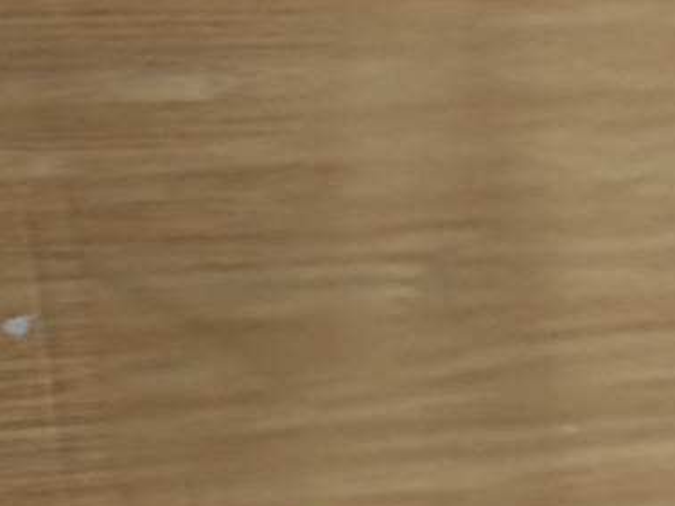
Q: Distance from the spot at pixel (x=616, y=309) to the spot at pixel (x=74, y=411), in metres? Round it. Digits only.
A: 0.10
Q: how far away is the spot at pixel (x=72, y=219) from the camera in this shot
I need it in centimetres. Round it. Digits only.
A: 23
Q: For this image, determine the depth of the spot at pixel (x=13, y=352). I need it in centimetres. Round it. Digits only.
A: 23
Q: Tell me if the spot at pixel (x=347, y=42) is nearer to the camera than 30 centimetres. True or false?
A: True
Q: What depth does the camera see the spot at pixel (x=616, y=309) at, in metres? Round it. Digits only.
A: 0.23
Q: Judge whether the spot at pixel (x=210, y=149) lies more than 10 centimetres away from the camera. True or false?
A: True
